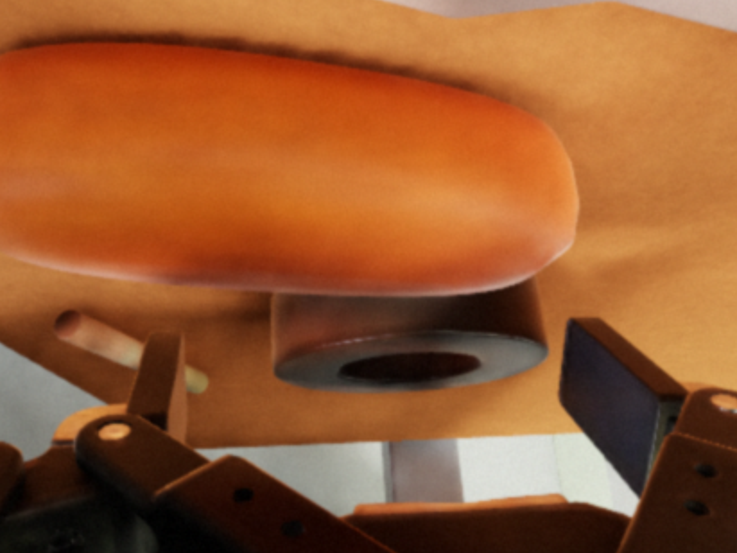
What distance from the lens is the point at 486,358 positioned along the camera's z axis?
0.563 feet

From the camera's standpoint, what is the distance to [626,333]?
24.0 cm

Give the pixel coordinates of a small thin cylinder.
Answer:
(117, 343)

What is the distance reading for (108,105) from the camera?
0.075 m

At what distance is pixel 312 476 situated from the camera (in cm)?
88.0

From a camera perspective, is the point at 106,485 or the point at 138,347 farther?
the point at 138,347

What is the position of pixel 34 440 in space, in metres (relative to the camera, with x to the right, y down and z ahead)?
(-0.411, 0.202, 0.867)

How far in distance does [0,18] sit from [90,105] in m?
0.015

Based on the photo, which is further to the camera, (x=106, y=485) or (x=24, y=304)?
(x=24, y=304)

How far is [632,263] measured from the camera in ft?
0.570

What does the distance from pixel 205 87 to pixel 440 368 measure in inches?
5.07

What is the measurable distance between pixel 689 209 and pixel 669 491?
0.068 metres

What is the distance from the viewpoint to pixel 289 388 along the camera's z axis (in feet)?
0.981

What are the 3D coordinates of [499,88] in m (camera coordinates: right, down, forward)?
(0.018, -0.026, 0.099)

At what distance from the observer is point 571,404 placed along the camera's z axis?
0.166 metres

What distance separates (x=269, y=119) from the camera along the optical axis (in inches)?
3.14

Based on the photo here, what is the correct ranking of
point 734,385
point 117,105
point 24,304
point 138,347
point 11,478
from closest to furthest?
point 117,105, point 11,478, point 24,304, point 138,347, point 734,385
